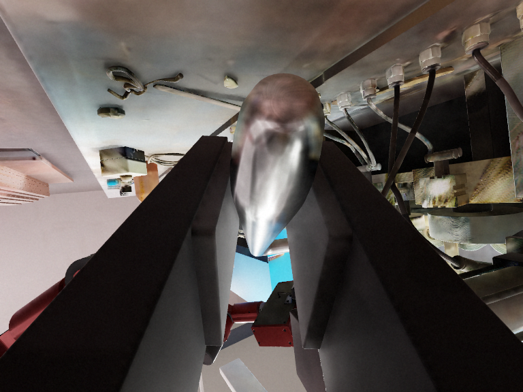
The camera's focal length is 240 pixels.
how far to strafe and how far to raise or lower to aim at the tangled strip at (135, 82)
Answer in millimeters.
141 mm left and 8 mm up in the tool frame.
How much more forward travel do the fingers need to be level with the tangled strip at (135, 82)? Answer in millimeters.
The tangled strip at (135, 82) is 235 mm ahead.
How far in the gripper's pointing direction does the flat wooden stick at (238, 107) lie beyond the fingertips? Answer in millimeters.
328 mm more.
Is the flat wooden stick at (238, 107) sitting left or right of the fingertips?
Confirmed: left.
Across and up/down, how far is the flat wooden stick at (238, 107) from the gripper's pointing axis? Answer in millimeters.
Aligning the claw with the flat wooden stick at (238, 107) in the tool frame takes 38 mm left and 35 mm down.
